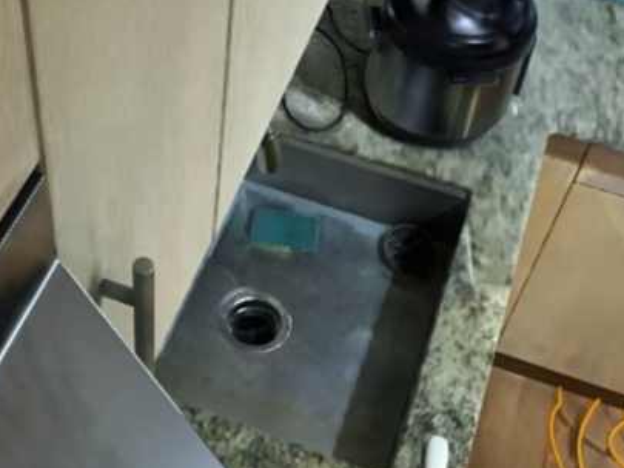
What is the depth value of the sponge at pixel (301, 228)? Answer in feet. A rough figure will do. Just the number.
6
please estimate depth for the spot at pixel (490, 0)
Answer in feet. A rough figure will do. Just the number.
6
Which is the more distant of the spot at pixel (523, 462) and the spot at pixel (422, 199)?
spot at pixel (523, 462)
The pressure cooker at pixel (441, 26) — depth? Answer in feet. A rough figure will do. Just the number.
5
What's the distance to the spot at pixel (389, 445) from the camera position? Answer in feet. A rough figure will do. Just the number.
5
